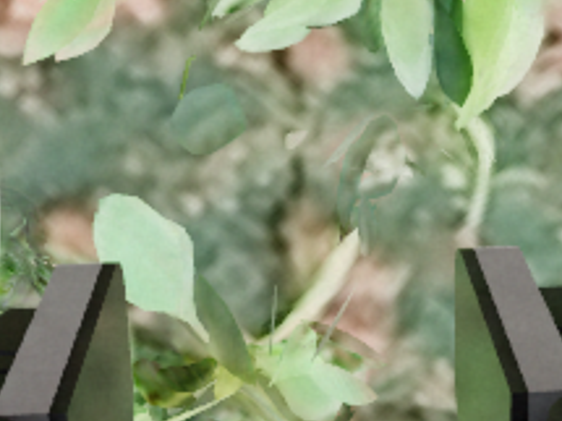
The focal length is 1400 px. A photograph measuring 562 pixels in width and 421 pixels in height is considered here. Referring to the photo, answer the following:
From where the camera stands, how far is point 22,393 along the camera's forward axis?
0.416 ft

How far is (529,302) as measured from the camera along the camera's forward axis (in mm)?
140

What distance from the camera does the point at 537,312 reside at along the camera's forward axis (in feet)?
0.450

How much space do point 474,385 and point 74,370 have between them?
0.042 metres

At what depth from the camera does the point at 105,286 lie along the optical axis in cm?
14.8

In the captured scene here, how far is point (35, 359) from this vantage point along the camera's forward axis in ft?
0.436

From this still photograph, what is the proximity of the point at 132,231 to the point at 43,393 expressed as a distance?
135mm

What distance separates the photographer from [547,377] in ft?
0.408

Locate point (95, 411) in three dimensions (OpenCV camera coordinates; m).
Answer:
(-0.018, 0.019, 0.138)

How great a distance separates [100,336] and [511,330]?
0.041 m

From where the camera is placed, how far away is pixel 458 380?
0.160 meters

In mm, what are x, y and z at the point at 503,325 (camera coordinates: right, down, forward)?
(21, 11, 135)

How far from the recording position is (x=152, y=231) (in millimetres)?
261
